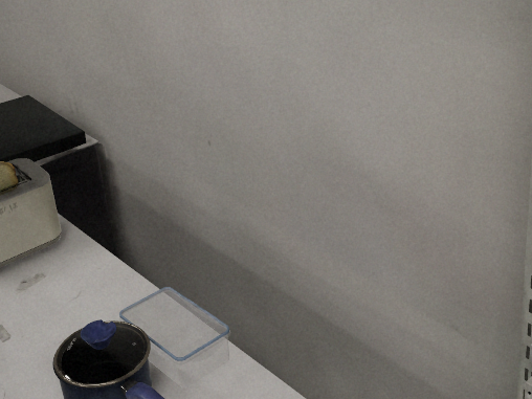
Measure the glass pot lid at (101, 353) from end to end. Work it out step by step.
True size: about 17.1 cm
Endpoints: (58, 375), (145, 332)
Apparent size = sqrt((145 - 58)^2 + (375 - 332)^2) = 97 px
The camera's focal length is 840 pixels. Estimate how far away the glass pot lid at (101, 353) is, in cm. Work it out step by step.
Depth = focal length * true size / apparent size = 840 * 17.1 / 97 = 148.1 cm
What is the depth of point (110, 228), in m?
2.969
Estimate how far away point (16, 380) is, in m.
1.584
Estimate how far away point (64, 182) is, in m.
2.792
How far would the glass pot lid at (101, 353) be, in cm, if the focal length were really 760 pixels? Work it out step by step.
Depth = focal length * true size / apparent size = 760 * 17.1 / 97 = 134.0 cm
